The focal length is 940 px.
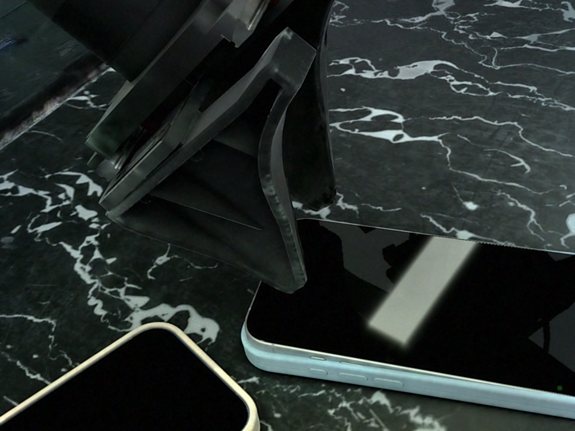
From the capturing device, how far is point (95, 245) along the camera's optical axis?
459 millimetres

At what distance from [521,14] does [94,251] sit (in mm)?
292

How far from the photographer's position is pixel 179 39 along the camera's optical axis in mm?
291

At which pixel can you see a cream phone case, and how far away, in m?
(254, 422), 0.351 m

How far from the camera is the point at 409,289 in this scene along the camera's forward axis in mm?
382

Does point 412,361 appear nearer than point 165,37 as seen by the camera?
No

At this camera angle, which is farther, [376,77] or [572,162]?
[376,77]

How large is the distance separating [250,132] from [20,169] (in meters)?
0.25

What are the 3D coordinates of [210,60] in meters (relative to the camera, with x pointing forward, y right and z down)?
(0.326, -0.027, -0.054)

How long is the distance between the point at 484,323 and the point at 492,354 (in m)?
0.01

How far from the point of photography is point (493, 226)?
429mm

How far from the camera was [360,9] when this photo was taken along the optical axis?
0.59 meters

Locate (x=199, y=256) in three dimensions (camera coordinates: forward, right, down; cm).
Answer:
(44.2, -4.1, 1.9)

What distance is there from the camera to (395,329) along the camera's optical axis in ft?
1.21

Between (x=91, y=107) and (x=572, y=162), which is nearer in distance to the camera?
(x=572, y=162)

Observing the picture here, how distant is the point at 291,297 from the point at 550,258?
0.354 ft

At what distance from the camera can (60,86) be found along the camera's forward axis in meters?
0.60

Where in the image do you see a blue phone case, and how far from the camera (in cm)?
[300, 364], 37.0 cm

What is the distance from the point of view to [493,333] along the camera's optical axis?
0.36 m
